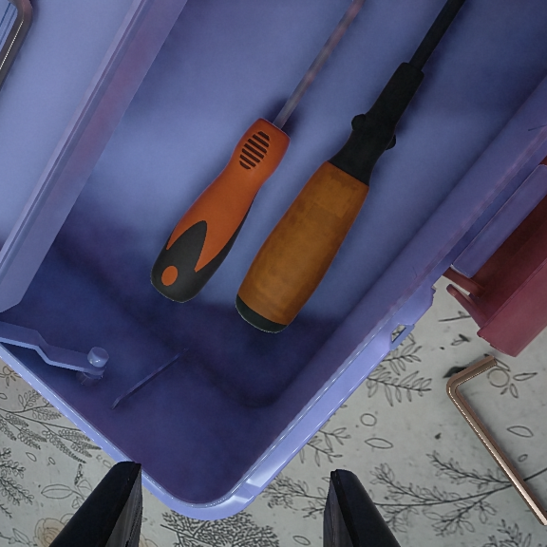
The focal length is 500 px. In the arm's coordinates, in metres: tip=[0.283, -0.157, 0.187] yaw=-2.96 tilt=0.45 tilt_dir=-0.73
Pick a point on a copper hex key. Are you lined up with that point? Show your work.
Copper hex key: at (454, 383)
Spot straight below the gripper: (324, 330)
Offset right in the picture ≈ 0.053 m
Offset up in the picture ≈ -0.014 m
Picture right, in the arm's axes = (cos(yaw), sin(yaw)) = (cos(-2.96), sin(-2.96)) = (-0.984, -0.181)
Picture up, in the arm's axes = (-sin(yaw), cos(yaw)) = (0.181, -0.984)
Move = offset right · picture right + offset up · picture up = 0.053 · (-0.984, -0.181) + (-0.014) · (0.181, -0.984) = (-0.055, 0.004) m
Goal = tip + move = (0.283, -0.157) + (-0.055, 0.004) = (0.228, -0.153) m
Distance to move = √((-0.055)² + 0.004²) = 0.055 m
Lined up (within 0.02 m)? 0.055 ≥ 0.02, so no
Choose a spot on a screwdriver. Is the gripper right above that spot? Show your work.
Screwdriver: at (296, 254)
Spot straight below the gripper: (324, 330)
Offset right in the picture ≈ -0.010 m
Offset up in the picture ≈ 0.035 m
Picture right, in the arm's axes = (cos(yaw), sin(yaw)) = (cos(-2.96), sin(-2.96)) = (-0.984, -0.181)
Picture up, in the arm's axes = (-sin(yaw), cos(yaw)) = (0.181, -0.984)
Move = offset right · picture right + offset up · picture up = -0.010 · (-0.984, -0.181) + 0.035 · (0.181, -0.984) = (0.016, -0.033) m
Goal = tip + move = (0.283, -0.157) + (0.016, -0.033) = (0.299, -0.190) m
Distance to move = √(0.016² + (-0.033)²) = 0.037 m
Lined up (within 0.02 m)? 0.037 ≥ 0.02, so no
